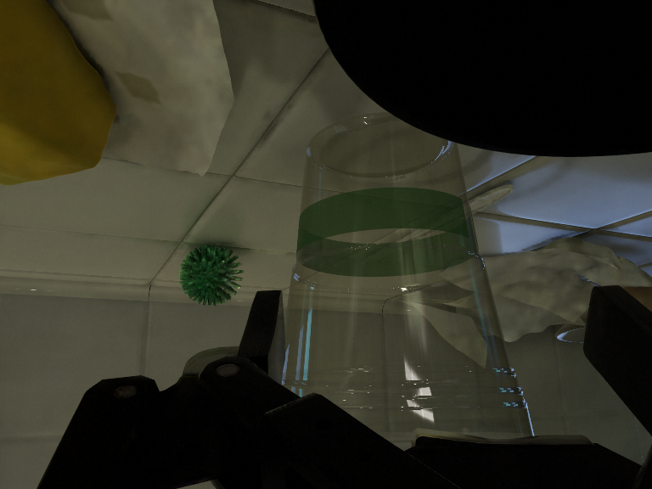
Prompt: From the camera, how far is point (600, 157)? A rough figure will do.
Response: 24cm

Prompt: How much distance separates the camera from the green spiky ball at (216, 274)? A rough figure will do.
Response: 34cm

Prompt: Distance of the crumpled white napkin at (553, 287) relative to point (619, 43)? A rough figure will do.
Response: 36cm

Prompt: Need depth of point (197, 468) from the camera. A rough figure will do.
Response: 11cm

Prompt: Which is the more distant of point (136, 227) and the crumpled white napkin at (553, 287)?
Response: the crumpled white napkin at (553, 287)

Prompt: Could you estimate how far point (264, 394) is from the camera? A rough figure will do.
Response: 10cm

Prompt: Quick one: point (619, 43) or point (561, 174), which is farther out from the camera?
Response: point (561, 174)

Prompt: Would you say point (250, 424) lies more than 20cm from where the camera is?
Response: no

